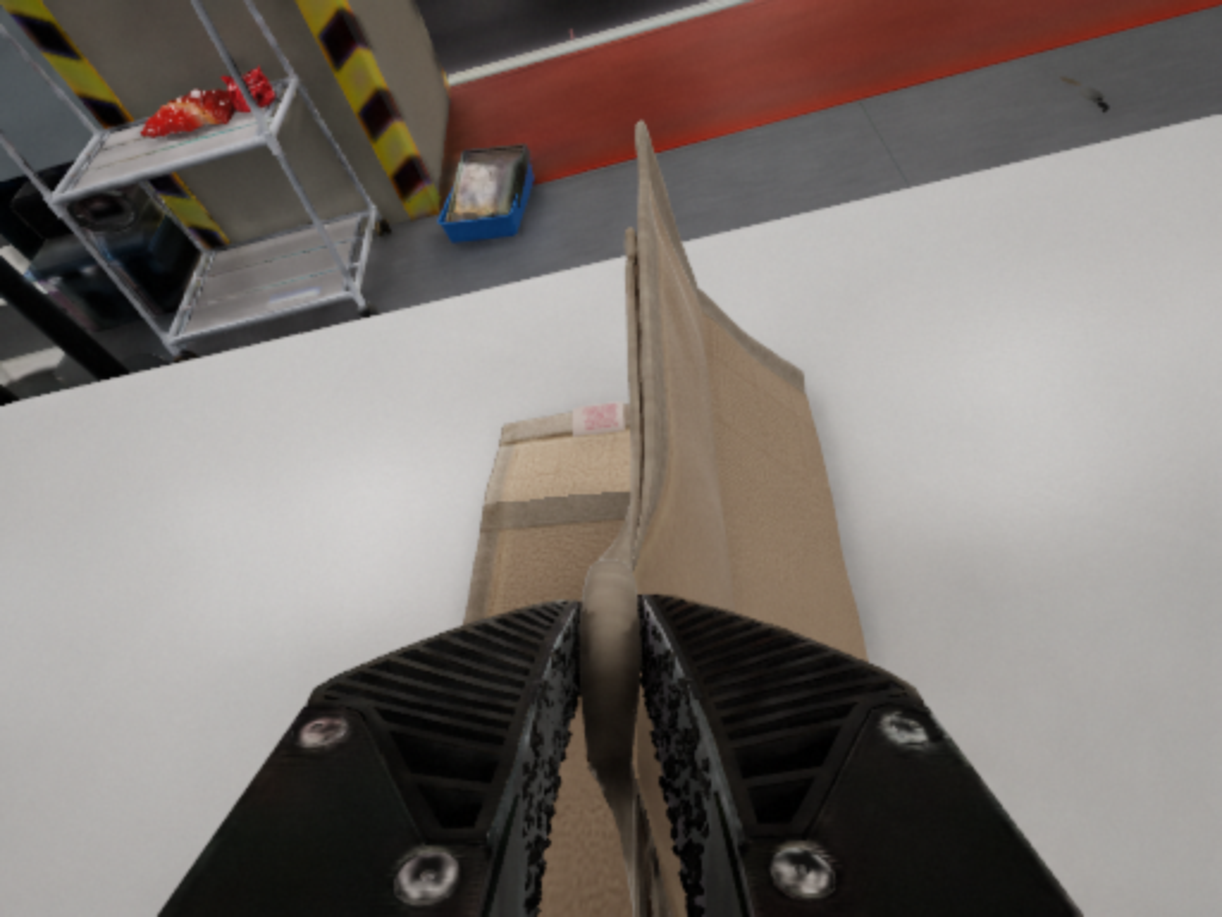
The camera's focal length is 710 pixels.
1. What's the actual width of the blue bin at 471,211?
Probably around 0.23 metres.
